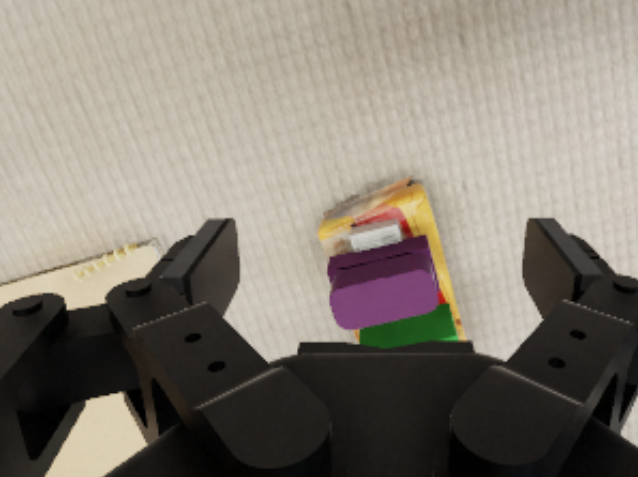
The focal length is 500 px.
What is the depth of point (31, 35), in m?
0.300
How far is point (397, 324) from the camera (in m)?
0.332
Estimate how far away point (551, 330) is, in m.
0.082
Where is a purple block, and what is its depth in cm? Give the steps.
Position in the image: (373, 296)
Edges: (330, 297), (436, 271)
Size in the image = sqrt((436 - 330)^2 + (297 - 271)^2) = 109 px
Real size ≈ 6.5 cm
Depth = focal length * real size / size in the image = 500 * 6.5 / 109 = 29.8 cm
